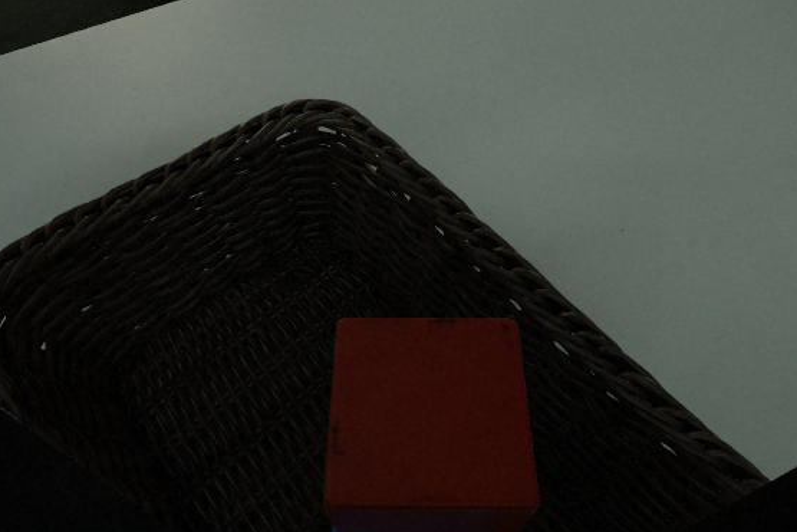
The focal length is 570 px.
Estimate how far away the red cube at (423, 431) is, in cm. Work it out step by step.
Physical size ≈ 4.9 cm
Endpoints: (328, 430), (531, 433)
Size in pixels = √((531 − 328)² + (433 − 430)²) = 203 px
Distance from the camera = focal length × physical size ÷ size in pixels = 570 × 4.9 ÷ 203 = 13.8 cm
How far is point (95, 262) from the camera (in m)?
0.249
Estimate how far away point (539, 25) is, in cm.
46.2
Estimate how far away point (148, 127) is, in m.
0.403
